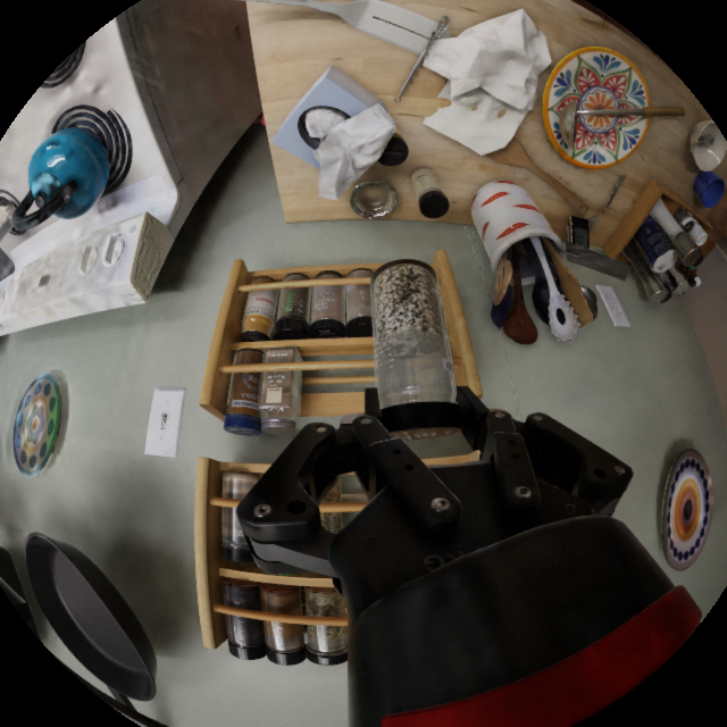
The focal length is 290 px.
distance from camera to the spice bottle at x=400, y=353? Approximately 15.5 centimetres
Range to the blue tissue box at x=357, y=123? Approximately 27.0 centimetres
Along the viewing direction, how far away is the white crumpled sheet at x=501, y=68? Approximately 24.6 centimetres
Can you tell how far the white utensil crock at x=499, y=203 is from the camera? Approximately 43.3 centimetres
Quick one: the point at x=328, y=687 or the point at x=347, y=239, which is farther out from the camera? The point at x=347, y=239
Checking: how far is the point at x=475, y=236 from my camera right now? Approximately 56.6 centimetres
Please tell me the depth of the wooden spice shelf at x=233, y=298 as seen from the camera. Approximately 37.3 centimetres
